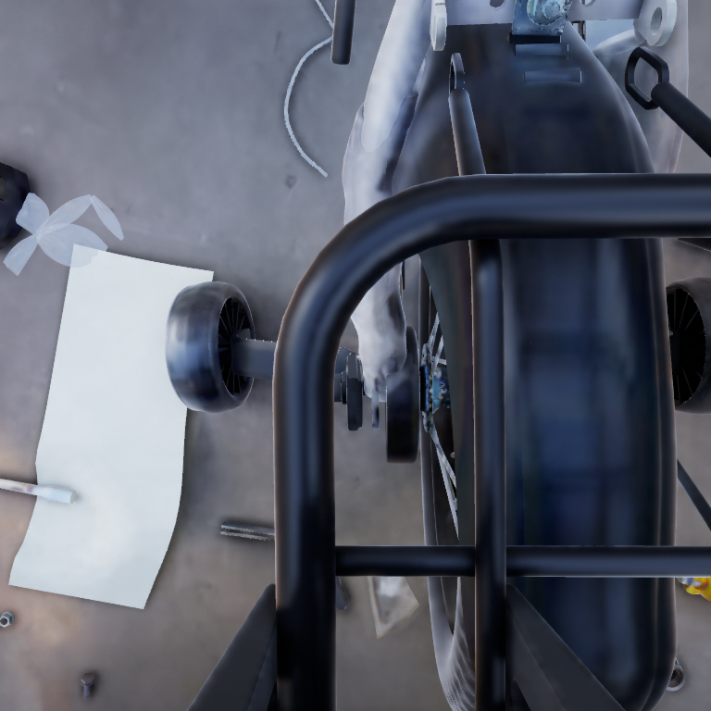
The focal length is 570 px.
From the wrist camera view, is the small plastic bag @ 401,599 on the gripper's left side? Answer yes or no.
no

What distance is the small plastic bag @ 401,599 from the camera at? (in centimetres)
50.9 centimeters

